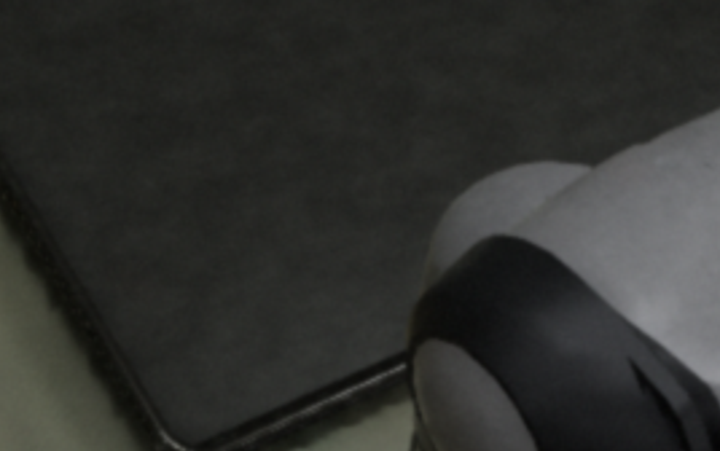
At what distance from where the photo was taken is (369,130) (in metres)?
1.354

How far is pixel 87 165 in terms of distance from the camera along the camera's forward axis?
50.55 inches

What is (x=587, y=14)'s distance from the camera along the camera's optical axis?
1.449 meters

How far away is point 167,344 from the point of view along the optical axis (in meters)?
1.242

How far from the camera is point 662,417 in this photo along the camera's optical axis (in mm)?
746

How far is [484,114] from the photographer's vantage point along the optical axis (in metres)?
1.386

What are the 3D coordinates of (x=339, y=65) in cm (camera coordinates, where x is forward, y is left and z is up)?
(137.2, 1.1, 9.0)

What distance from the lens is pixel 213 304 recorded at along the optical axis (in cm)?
126.3

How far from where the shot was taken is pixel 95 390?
4.017ft

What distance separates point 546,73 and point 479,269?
65.1 centimetres

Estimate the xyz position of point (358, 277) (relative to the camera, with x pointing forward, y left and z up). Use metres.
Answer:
(1.300, 0.001, -0.028)

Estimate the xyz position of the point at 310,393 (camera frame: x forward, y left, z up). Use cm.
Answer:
(125.4, 2.6, -8.6)

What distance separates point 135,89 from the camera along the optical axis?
1319 millimetres

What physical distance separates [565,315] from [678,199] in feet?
0.195
